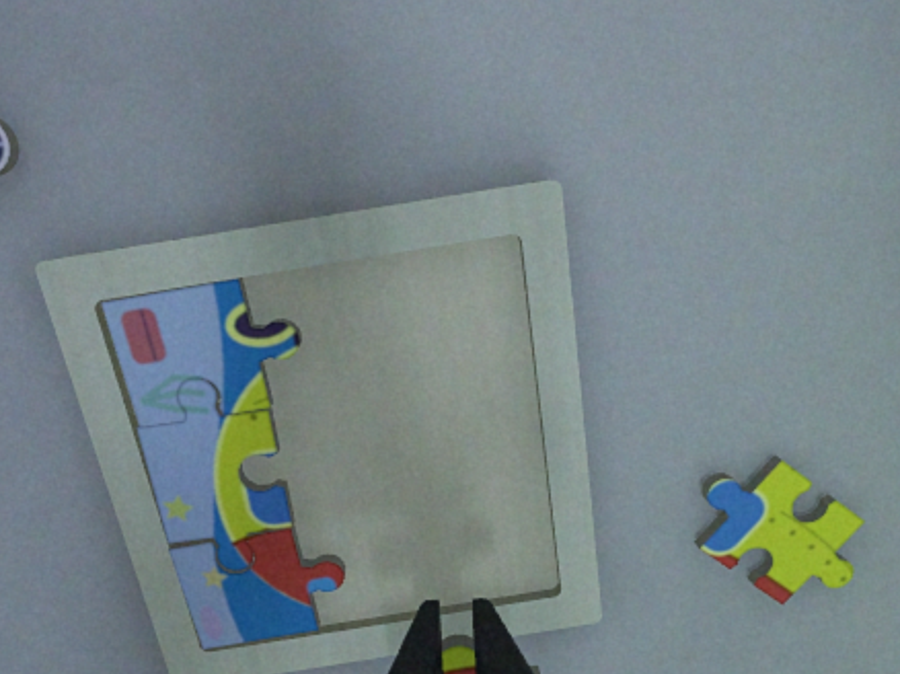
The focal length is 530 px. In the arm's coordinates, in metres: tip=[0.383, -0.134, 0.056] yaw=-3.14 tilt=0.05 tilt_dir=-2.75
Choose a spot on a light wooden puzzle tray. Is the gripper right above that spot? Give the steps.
Light wooden puzzle tray: pixel (430, 412)
Going straight down, the gripper lands at: (446, 533)
Offset right in the picture ≈ -0.002 m
Offset up in the picture ≈ 0.031 m
Picture right, in the arm's axes = (cos(yaw), sin(yaw)) = (cos(-3.14), sin(-3.14)) = (-1.000, -0.002)
Picture up, in the arm's axes = (-sin(yaw), cos(yaw)) = (0.002, -1.000)
Move = offset right · picture right + offset up · picture up = -0.002 · (-1.000, -0.002) + 0.031 · (0.002, -1.000) = (0.002, -0.031) m
New position = tip + move = (0.383, -0.134) + (0.002, -0.031) = (0.385, -0.165) m
Length of the move = √(0.002² + (-0.031)²) = 0.031 m
Lined up (within 0.02 m)? 0.031 ≥ 0.02, so no
